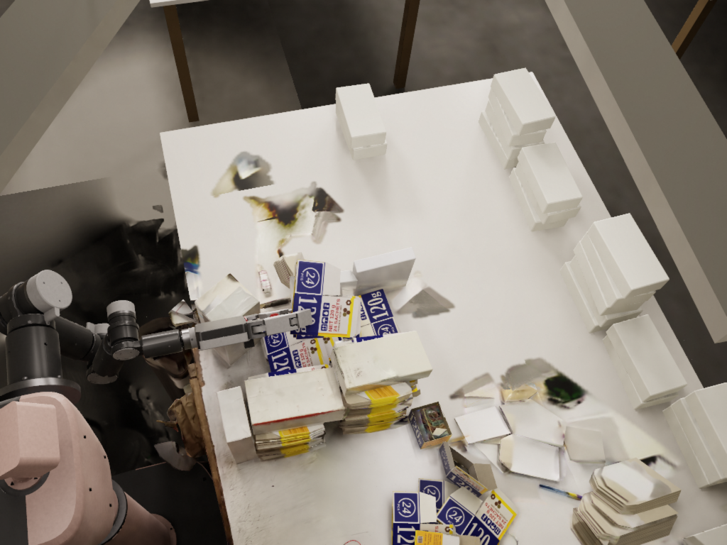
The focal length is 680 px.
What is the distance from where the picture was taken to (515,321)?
2.061 metres

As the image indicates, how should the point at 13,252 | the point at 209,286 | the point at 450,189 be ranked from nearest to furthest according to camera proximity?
1. the point at 209,286
2. the point at 450,189
3. the point at 13,252

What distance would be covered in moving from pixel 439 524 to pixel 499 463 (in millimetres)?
254

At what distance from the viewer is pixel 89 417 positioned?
8.405 feet

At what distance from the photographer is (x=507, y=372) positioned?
6.484 ft

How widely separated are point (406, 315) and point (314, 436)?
1.659ft

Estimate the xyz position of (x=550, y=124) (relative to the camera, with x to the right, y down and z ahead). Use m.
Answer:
(0.608, -0.481, 2.198)

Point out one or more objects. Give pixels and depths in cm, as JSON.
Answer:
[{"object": "white rectangular block", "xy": [388, 359], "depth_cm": 170.4}]

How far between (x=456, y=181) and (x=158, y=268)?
1363 mm

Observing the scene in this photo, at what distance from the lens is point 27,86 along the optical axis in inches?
32.28

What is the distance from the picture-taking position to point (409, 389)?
5.626ft

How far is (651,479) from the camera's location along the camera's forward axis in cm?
178.1

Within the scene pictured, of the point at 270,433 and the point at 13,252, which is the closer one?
the point at 270,433

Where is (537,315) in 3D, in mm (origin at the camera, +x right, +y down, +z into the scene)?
(533, 132, 2076)

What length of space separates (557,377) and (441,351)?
348 millimetres

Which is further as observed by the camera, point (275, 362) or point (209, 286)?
point (209, 286)

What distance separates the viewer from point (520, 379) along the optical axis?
77.54 inches

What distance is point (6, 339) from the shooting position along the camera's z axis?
4.604 ft
